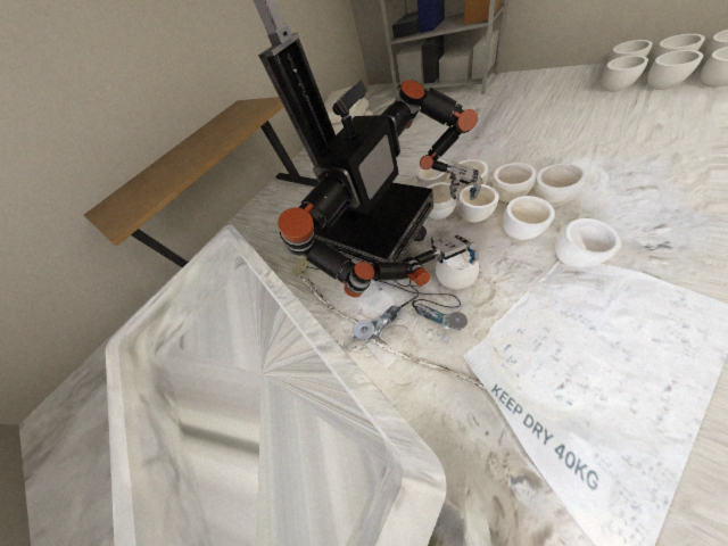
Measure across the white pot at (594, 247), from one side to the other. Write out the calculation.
Physical size ≈ 24.4 cm
Edge pixels: (588, 218), (588, 267)
Apparent size = 267 − 218 = 49 px
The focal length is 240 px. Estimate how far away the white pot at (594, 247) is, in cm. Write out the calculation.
Depth = focal length × physical size ÷ apparent size = 240 × 24.4 ÷ 49 = 119.5 cm
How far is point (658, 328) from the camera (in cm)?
99.8
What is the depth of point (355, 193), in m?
0.989
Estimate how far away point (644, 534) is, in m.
0.738
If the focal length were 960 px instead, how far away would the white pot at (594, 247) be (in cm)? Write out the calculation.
Depth = focal length × physical size ÷ apparent size = 960 × 24.4 ÷ 49 = 478.0 cm
